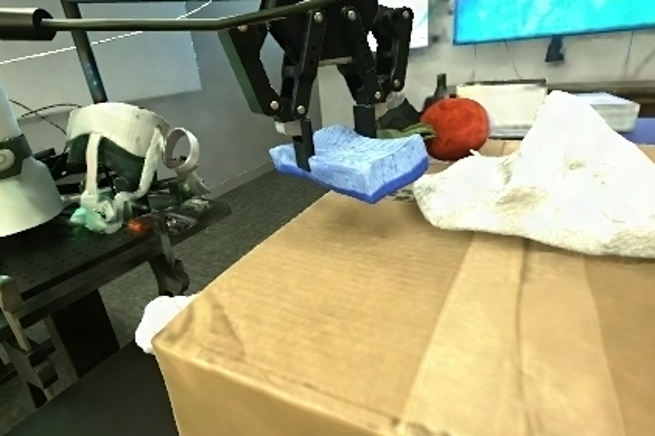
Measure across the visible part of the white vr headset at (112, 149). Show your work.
True size ≈ 23.6 cm
Endpoints: (94, 231), (123, 103)
Size in the image = √((123 − 94)² + (231 − 103)²) = 131 px
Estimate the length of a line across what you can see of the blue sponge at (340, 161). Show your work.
True size ≈ 12.0 cm
Endpoints: (271, 153), (424, 172)
Size in the image = √((424 − 271)² + (172 − 153)²) = 154 px
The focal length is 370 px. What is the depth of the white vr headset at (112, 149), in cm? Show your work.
Depth = focal length × true size / size in the image = 370 × 23.6 / 131 = 66.7 cm
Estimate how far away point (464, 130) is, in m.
0.394
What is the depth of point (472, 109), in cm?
39.8
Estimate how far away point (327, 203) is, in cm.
34.3
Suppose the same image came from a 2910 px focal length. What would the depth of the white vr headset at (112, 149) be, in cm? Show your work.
Depth = focal length × true size / size in the image = 2910 × 23.6 / 131 = 524.2 cm
